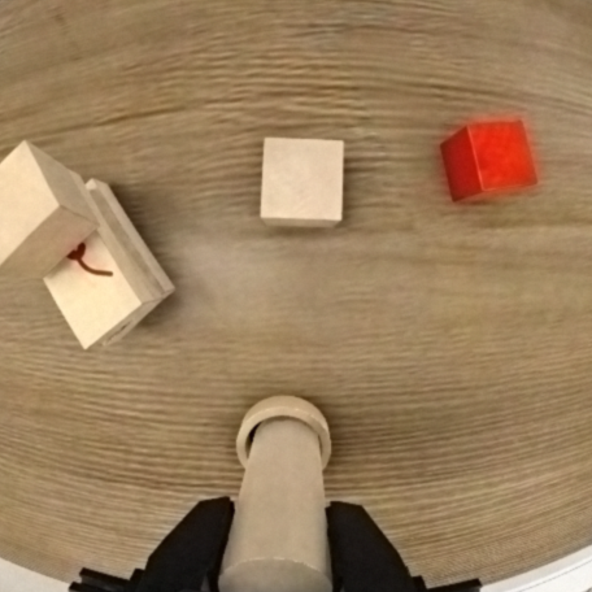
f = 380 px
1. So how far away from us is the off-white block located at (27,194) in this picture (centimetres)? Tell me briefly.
The camera is 8.6 cm from the off-white block located at (27,194).
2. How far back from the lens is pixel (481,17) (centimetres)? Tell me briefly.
Roughly 15.0 cm from the viewpoint.
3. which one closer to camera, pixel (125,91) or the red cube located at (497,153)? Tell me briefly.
The red cube located at (497,153) is closer to the camera.
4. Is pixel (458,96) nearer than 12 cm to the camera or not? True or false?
False
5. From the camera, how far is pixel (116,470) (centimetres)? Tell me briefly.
Maybe 17.2 cm.
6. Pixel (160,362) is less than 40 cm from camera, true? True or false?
True
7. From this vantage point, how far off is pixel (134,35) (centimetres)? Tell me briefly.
Pixel (134,35) sits about 15.0 cm away.
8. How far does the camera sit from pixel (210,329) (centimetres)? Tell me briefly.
Close to 16.4 cm.
